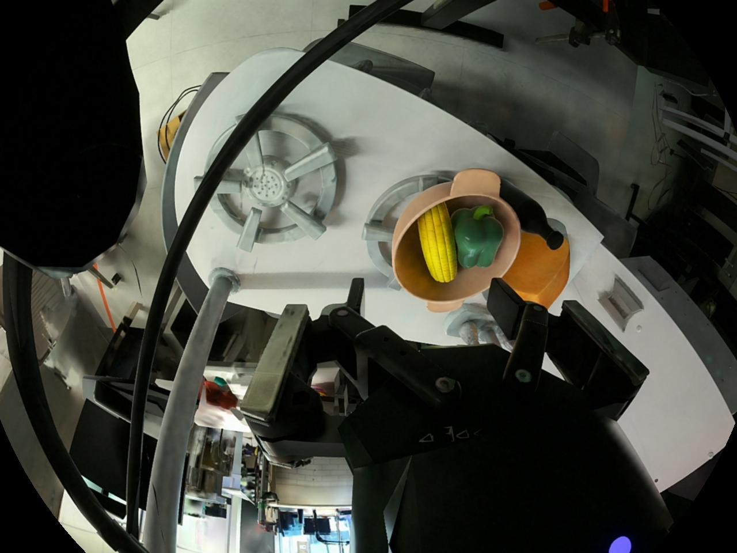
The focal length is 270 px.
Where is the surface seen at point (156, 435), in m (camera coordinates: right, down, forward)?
(-1.191, 0.893, 1.019)

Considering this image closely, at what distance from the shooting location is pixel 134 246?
1.146 metres

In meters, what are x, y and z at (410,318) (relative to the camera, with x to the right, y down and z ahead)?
(0.061, 0.061, 0.384)

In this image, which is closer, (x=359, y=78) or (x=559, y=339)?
(x=559, y=339)

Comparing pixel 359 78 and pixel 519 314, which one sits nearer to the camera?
pixel 519 314

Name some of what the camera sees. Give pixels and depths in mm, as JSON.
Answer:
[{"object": "yellow toy corn", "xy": [429, 230], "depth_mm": 220}, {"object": "green toy pepper", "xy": [466, 227], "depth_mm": 214}]

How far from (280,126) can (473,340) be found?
1.140ft

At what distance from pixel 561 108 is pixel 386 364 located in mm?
1528

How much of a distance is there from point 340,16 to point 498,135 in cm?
84.3

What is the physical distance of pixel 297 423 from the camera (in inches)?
2.62

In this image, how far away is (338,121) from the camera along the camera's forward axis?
213mm

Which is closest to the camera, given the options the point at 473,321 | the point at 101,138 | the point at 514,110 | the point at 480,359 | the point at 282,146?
the point at 101,138

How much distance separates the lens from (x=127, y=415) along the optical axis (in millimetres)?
692

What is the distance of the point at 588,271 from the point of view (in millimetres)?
353

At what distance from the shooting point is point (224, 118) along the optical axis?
0.193 metres

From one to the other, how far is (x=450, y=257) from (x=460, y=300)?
0.166ft

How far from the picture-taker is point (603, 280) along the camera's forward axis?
0.322 m

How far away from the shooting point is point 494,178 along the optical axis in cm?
17.5
